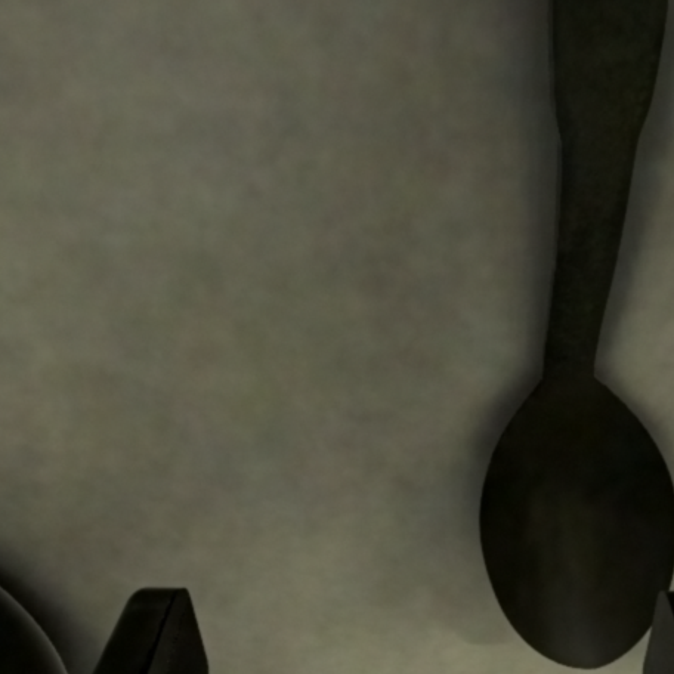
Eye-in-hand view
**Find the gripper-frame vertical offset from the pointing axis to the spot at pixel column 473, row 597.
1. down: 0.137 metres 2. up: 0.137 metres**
1. down: 0.137 metres

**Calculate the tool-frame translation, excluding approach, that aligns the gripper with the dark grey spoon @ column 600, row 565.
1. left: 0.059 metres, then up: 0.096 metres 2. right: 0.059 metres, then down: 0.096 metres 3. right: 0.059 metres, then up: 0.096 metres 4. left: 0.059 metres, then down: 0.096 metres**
2. right: 0.059 metres, then down: 0.096 metres

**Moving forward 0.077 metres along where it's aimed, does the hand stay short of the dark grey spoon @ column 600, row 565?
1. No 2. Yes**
2. Yes

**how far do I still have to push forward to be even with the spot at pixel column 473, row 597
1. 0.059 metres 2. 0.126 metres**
2. 0.126 metres

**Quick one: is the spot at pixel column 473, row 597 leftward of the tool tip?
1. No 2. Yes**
1. No

